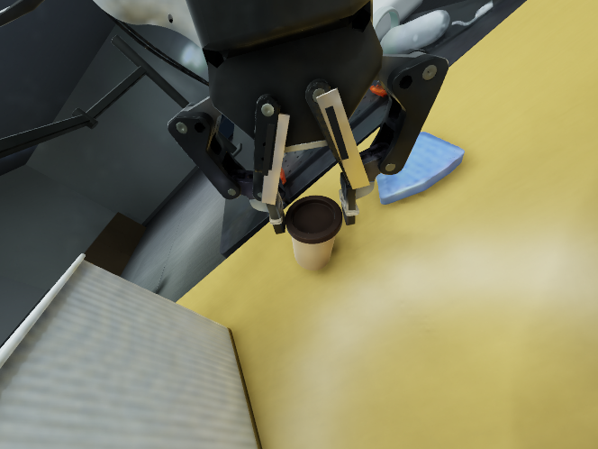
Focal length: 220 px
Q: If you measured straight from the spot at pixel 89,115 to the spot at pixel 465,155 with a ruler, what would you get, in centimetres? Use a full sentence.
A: Measured in 3D, the distance from the spot at pixel 89,115 to the spot at pixel 465,155 is 78.1 centimeters.
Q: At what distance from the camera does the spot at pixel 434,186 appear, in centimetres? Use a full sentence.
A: The distance between the lens and the spot at pixel 434,186 is 19.2 centimeters.
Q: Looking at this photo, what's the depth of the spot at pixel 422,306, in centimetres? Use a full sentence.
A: By my estimate, the spot at pixel 422,306 is 15.0 centimeters from the camera.
